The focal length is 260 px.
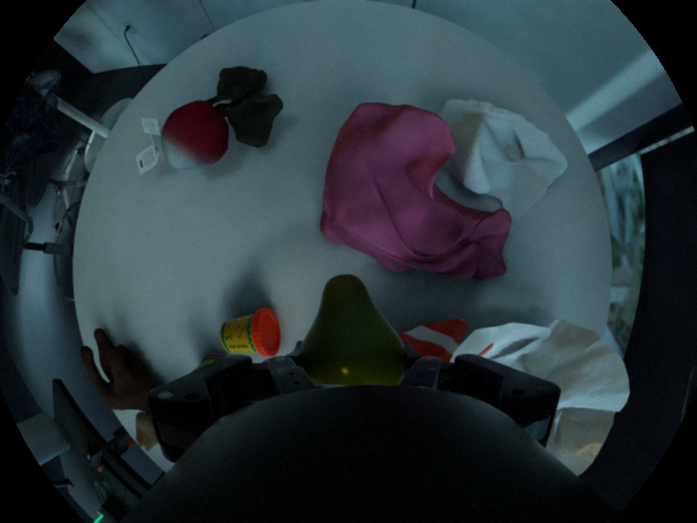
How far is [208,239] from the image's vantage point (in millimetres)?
284

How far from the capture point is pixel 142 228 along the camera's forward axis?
0.284 m

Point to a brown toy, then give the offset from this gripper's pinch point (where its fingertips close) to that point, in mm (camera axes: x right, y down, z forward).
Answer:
[124,386], offset (-301, 104, 57)

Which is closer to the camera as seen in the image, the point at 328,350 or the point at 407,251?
the point at 328,350

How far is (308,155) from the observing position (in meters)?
0.292

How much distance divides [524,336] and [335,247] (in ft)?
0.769

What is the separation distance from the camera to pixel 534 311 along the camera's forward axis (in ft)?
0.932

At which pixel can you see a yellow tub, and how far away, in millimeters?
(241, 330), 239 millimeters

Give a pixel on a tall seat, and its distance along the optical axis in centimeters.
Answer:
(70, 251), 69.1 centimeters

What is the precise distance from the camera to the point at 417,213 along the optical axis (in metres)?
0.242

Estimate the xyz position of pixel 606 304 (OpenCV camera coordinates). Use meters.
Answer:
(0.466, 0.078, 0.286)

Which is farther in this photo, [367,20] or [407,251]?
[367,20]

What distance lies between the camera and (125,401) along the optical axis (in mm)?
211

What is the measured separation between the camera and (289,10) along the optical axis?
1.020ft

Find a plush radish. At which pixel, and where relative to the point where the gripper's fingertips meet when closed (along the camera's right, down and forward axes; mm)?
[194,139], offset (-157, -185, 43)

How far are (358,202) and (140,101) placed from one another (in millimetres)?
479

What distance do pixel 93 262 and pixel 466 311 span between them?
57.9 cm

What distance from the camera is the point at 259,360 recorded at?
27.7 cm

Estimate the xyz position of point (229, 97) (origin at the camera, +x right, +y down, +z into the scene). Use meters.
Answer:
(-0.146, -0.200, 0.243)

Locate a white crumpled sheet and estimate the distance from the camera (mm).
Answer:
(524, 172), 293 mm

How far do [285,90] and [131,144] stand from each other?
0.287 metres

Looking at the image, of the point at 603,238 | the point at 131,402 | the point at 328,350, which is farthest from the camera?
the point at 603,238
